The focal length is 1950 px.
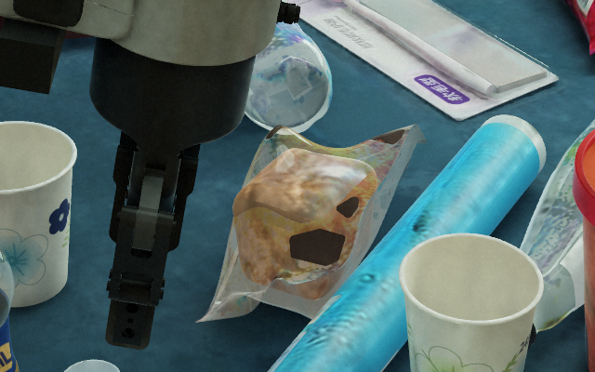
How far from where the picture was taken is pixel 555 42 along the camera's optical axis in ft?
4.345

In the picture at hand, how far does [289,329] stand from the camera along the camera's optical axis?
106.3 cm

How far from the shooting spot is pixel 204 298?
108.7 cm

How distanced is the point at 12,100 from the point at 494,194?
1.123 ft

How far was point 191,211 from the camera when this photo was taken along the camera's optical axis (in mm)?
1159

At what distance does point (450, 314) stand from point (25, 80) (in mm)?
270

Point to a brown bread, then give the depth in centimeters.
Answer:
[302, 234], 104.2 centimeters

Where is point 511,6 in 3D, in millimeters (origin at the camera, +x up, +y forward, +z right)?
(126, 1368, 150)

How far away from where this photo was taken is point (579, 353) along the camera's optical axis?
3.423 ft

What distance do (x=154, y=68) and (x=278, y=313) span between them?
24.0 cm

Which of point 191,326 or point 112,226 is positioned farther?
point 191,326

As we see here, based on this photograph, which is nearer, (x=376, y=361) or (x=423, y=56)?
(x=376, y=361)

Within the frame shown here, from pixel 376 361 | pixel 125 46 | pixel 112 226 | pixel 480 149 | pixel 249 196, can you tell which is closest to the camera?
pixel 125 46

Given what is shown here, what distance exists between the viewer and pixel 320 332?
0.989m

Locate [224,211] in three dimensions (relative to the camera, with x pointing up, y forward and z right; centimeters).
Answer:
(-1.5, 115.9, -4.3)

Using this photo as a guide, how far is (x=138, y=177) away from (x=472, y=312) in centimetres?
20.8

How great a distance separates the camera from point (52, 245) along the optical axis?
41.98 inches

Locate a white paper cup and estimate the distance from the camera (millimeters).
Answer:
[461, 305], 1010 millimeters

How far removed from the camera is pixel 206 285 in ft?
3.602
